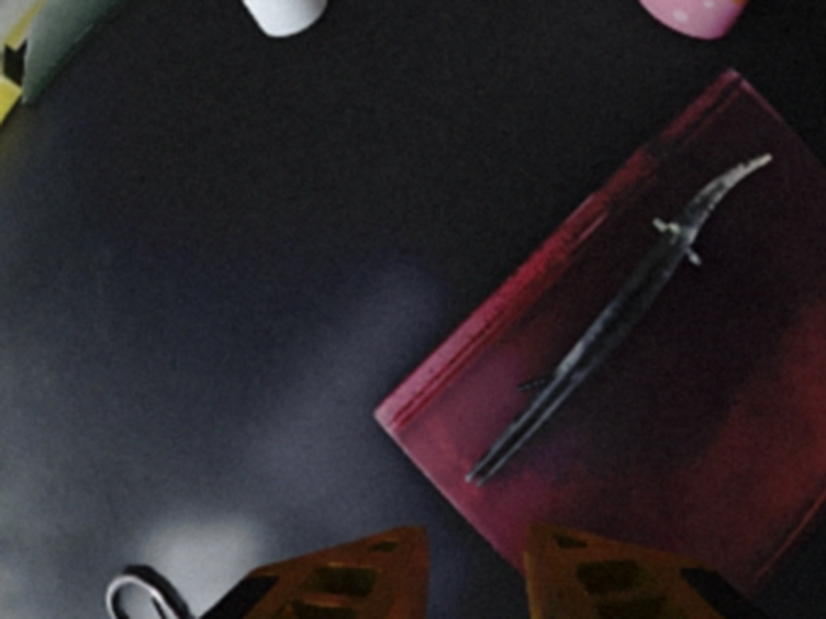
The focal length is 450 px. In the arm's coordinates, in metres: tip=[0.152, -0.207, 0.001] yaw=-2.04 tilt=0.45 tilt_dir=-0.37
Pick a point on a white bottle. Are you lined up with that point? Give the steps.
White bottle: pixel (305, 3)
Where the gripper would land: (480, 492)
Offset right in the picture: about -0.067 m
Offset up in the picture: about 0.197 m
Picture right, in the arm's axes = (cos(yaw), sin(yaw)) = (cos(-2.04), sin(-2.04)) = (-0.452, -0.892)
Picture up, in the arm's axes = (-sin(yaw), cos(yaw)) = (0.892, -0.452)
Move = offset right * picture right + offset up * picture up = -0.067 * (-0.452, -0.892) + 0.197 * (0.892, -0.452) = (0.206, -0.029) m
New position = tip + move = (0.152, -0.207) + (0.206, -0.029) = (0.358, -0.236) m
Length of the move = sqrt(0.206^2 + (-0.029)^2) = 0.208 m
Lined up (within 0.02 m)? 0.208 >= 0.02, so no
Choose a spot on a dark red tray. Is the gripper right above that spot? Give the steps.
Dark red tray: pixel (810, 339)
Where the gripper would land: (480, 492)
Offset right in the picture: about 0.121 m
Offset up in the picture: about 0.044 m
Picture right, in the arm's axes = (cos(yaw), sin(yaw)) = (cos(-2.04), sin(-2.04)) = (-0.452, -0.892)
Picture up, in the arm's axes = (-sin(yaw), cos(yaw)) = (0.892, -0.452)
Move = offset right * picture right + offset up * picture up = 0.121 * (-0.452, -0.892) + 0.044 * (0.892, -0.452) = (-0.015, -0.128) m
New position = tip + move = (0.152, -0.207) + (-0.015, -0.128) = (0.137, -0.335) m
Length of the move = sqrt((-0.015)^2 + (-0.128)^2) = 0.129 m
Lined up (within 0.02 m)? 0.129 >= 0.02, so no
